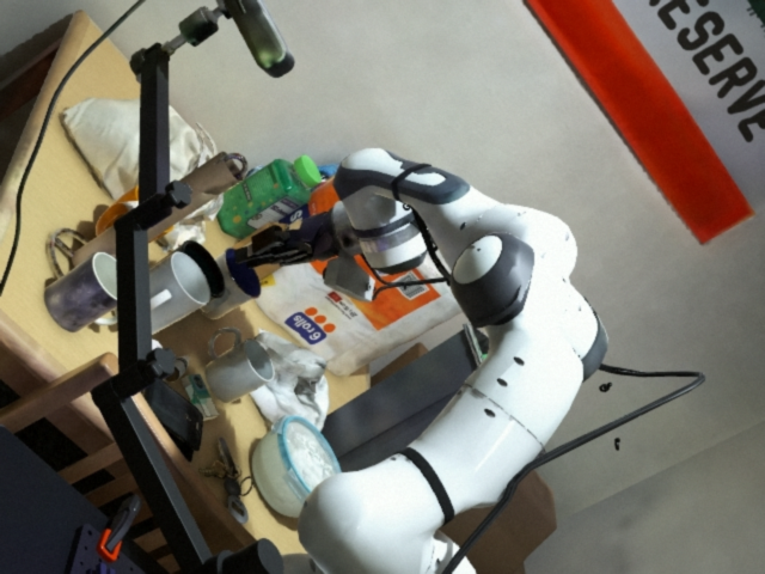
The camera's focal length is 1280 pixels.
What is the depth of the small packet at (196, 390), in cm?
195.9
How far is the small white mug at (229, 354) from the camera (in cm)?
204.8
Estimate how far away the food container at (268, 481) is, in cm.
198.6
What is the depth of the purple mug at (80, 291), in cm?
183.1
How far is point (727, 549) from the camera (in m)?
2.771
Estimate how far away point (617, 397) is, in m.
2.917
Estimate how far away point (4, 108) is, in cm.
237.1
